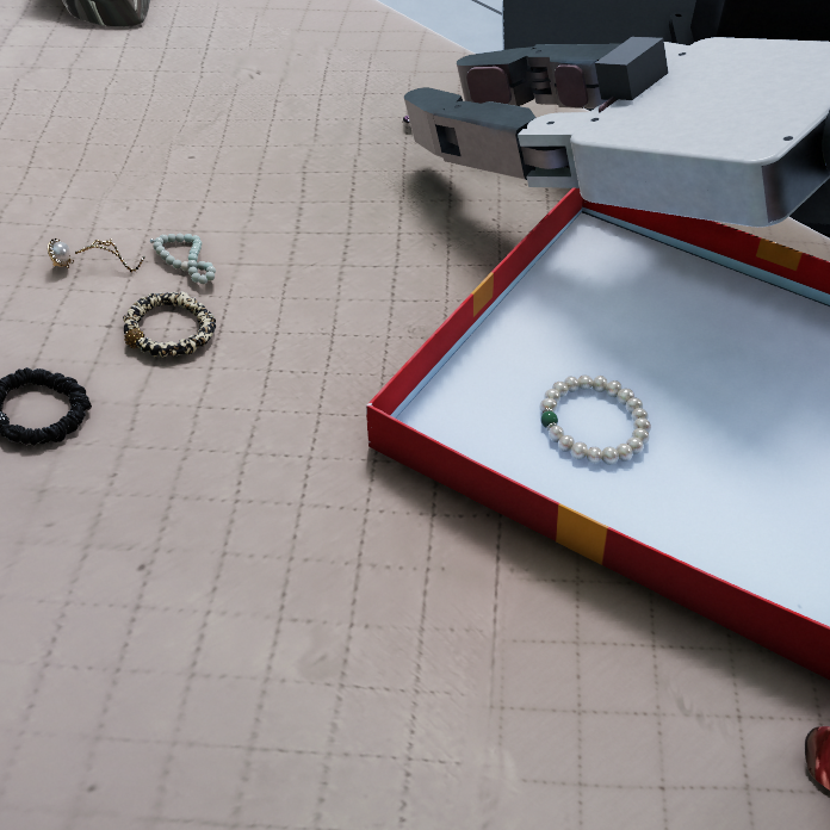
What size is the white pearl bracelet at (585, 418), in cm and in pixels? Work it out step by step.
Real span ≈ 5.8 cm
Opposite edges: (541, 415), (650, 423)
Apparent span = √((650 − 541)² + (423 − 415)²) = 109 px
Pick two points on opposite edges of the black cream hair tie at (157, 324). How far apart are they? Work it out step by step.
Real span ≈ 5.6 cm
Opposite edges: (124, 327), (215, 321)
Apparent span = √((215 − 124)² + (327 − 321)²) = 91 px
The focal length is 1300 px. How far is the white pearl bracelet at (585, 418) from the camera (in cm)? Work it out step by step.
Distance = focal length × real span ÷ apparent span = 1300 × 5.8 ÷ 109 = 69.2 cm
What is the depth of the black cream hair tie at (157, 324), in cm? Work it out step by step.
Distance = focal length × real span ÷ apparent span = 1300 × 5.6 ÷ 91 = 80.0 cm
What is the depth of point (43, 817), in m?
0.54
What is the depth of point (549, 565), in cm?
64.7
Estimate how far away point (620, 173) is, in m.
0.73
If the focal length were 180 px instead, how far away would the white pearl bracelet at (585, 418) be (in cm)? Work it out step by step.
Distance = focal length × real span ÷ apparent span = 180 × 5.8 ÷ 109 = 9.6 cm
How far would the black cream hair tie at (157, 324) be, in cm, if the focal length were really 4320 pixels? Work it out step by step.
Distance = focal length × real span ÷ apparent span = 4320 × 5.6 ÷ 91 = 265.8 cm
